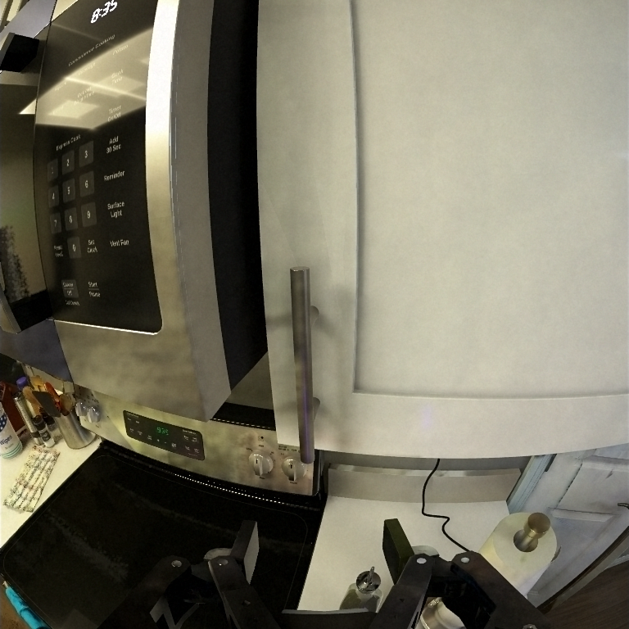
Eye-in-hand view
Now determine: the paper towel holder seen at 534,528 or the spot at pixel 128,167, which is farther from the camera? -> paper towel holder seen at 534,528
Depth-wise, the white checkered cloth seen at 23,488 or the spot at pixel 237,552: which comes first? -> spot at pixel 237,552
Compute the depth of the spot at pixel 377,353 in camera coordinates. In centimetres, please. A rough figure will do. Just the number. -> 22
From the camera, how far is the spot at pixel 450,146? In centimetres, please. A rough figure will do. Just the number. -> 16
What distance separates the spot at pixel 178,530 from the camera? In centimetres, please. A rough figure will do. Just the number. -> 57
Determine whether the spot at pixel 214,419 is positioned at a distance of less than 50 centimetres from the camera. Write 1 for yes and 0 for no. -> 0
